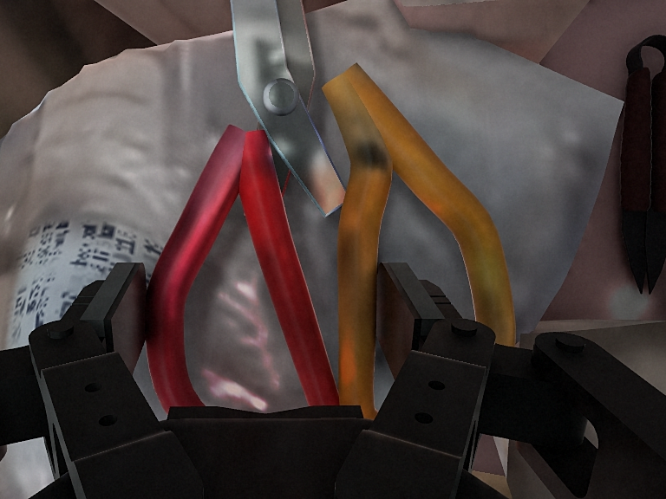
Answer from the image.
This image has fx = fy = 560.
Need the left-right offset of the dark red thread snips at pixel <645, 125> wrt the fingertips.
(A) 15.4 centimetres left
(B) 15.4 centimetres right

B

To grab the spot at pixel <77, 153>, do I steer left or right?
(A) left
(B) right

A

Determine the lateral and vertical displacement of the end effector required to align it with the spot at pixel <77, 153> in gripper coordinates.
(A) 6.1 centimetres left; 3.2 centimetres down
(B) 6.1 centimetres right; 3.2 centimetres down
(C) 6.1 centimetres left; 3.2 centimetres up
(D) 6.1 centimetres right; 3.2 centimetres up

C

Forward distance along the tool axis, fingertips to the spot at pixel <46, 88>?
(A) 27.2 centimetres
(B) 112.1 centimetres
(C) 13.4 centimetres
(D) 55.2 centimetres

C

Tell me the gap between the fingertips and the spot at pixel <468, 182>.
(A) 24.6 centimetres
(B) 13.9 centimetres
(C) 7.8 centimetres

C

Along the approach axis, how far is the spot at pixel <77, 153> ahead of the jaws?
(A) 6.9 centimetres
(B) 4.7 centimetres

B

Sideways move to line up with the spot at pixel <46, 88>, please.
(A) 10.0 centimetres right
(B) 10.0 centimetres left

B

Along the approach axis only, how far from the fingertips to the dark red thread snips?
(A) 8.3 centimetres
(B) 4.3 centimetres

A

